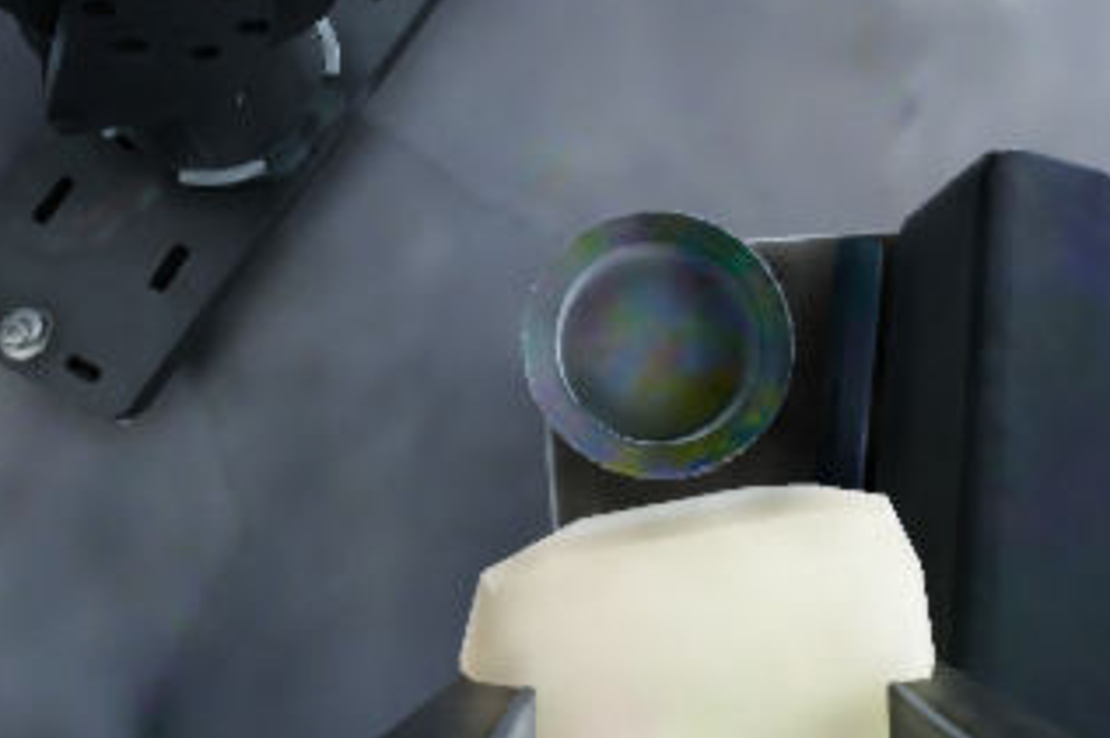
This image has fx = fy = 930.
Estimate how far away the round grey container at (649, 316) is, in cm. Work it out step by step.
True size ~ 4.1 cm
Edge pixels: (562, 248), (754, 440)
Apparent size = sqrt((754 - 562)**2 + (440 - 248)**2) = 272 px
Distance = focal length * true size / apparent size = 930 * 4.1 / 272 = 14.0 cm
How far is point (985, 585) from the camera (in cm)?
11.3
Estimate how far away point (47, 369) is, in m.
0.255
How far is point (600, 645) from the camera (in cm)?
7.0
